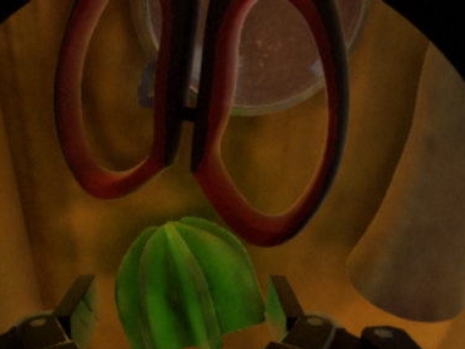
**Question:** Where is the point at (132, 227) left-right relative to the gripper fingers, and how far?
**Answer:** left by 2 centimeters

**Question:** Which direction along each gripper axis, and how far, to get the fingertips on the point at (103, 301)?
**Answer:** left by 4 centimeters / down by 2 centimeters / forward by 3 centimeters

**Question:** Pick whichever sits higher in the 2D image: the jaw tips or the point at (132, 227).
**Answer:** the point at (132, 227)

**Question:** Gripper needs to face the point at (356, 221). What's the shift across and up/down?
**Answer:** right by 8 centimeters / up by 3 centimeters

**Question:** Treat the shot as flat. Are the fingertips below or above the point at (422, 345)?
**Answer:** above

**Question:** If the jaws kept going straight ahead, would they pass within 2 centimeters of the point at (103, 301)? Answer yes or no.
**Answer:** no

